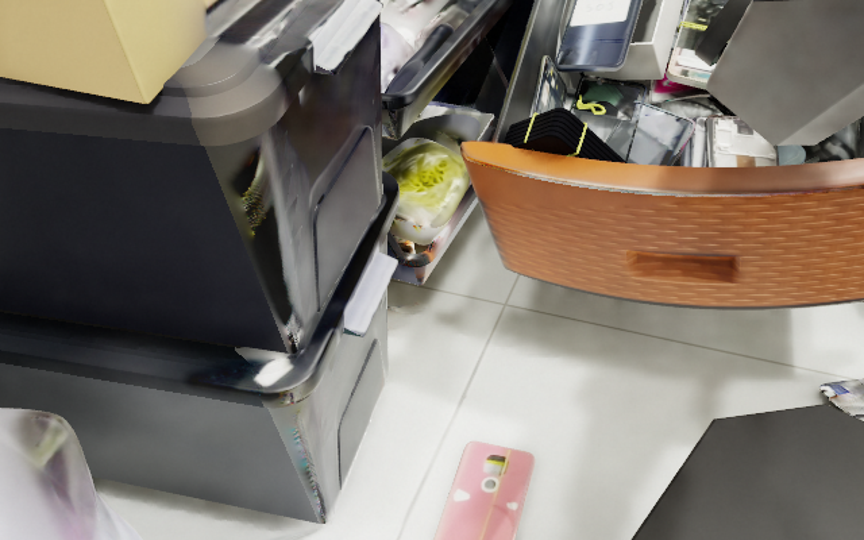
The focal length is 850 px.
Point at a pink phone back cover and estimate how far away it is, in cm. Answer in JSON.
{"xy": [493, 498], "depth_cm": 87.4}
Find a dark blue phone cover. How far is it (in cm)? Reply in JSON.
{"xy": [608, 30], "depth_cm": 92.0}
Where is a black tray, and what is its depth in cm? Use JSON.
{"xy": [469, 35], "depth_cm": 95.1}
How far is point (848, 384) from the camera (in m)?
0.94
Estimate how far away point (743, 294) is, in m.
0.86
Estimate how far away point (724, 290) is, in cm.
86.0
